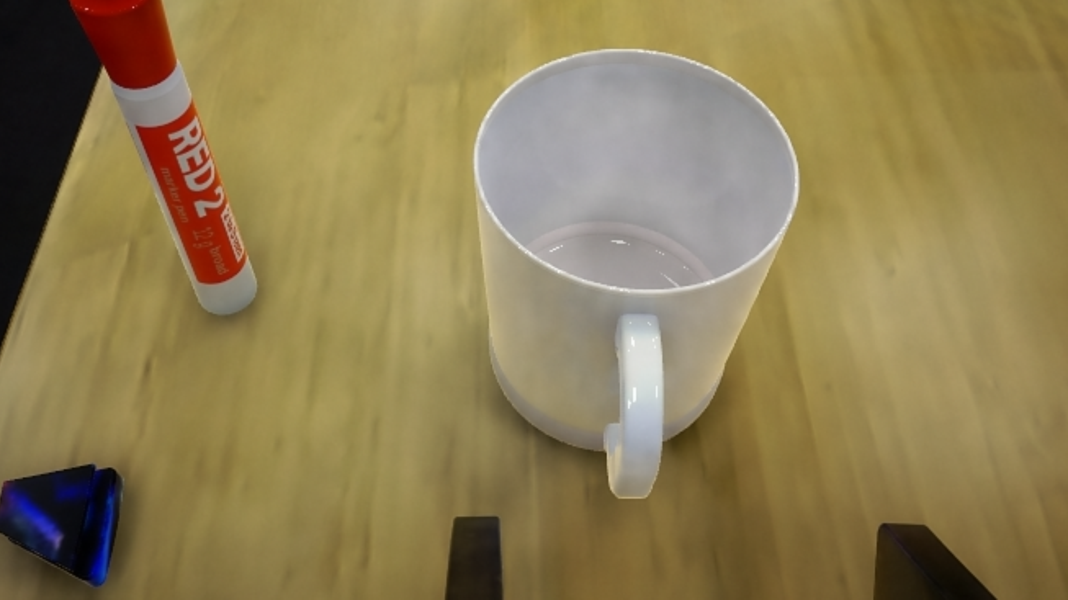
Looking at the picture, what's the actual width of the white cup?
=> approximately 6.7 centimetres
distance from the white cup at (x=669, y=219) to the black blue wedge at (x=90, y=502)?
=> approximately 17.1 centimetres
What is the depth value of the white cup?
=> approximately 28.7 centimetres
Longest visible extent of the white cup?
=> approximately 10.2 centimetres
